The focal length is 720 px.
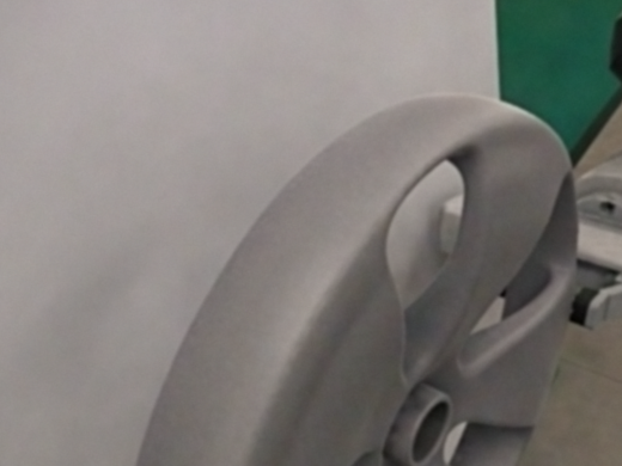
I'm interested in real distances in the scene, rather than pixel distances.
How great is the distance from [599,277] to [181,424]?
0.326 metres

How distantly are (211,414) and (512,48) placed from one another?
0.803m

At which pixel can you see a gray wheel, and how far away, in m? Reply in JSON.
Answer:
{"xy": [226, 464], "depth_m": 0.198}

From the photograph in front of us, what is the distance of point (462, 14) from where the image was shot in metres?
0.479

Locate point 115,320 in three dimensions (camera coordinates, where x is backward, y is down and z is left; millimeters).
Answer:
(-315, 38, 85)

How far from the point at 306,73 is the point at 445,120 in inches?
5.43

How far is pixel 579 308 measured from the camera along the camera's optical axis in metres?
0.403

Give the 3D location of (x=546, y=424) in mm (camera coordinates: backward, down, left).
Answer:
(-1430, 391, -480)

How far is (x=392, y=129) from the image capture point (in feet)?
0.794

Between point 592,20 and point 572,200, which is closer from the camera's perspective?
point 572,200

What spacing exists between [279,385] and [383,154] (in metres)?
0.081

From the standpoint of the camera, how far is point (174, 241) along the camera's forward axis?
0.329 metres

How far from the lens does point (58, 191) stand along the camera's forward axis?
276 mm

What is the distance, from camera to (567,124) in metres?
0.762

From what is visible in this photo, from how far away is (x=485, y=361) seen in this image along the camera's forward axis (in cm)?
35.1

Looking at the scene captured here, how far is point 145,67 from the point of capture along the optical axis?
0.292 m

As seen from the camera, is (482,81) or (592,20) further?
(592,20)

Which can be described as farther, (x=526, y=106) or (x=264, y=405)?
(x=526, y=106)
